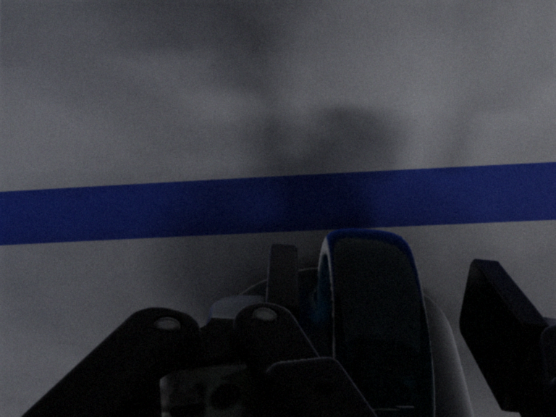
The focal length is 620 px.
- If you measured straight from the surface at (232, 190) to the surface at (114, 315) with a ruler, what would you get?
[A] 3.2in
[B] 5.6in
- A
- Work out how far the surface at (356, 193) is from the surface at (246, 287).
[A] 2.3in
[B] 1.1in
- A
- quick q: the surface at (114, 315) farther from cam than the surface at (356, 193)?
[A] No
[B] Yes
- B
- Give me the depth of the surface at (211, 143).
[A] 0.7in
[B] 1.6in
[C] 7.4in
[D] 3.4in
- C
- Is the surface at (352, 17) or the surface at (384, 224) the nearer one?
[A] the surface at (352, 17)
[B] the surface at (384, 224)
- A
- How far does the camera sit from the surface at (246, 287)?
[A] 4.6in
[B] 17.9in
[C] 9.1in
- C
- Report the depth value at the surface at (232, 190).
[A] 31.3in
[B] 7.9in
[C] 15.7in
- B
